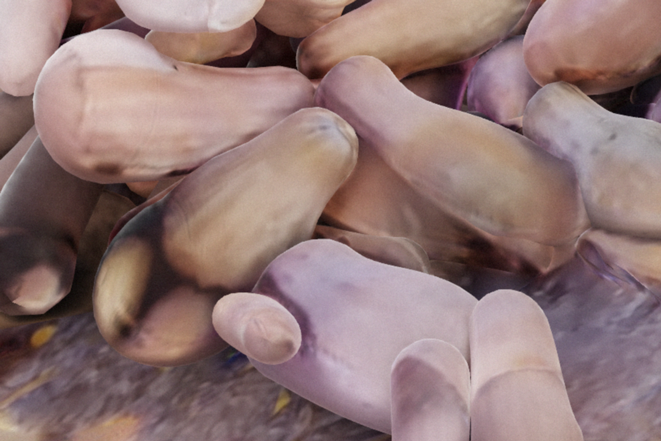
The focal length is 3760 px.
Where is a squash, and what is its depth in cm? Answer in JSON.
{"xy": [649, 166], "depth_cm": 387.0}
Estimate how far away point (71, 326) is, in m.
4.28
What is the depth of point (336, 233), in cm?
403.6
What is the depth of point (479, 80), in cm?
415.4
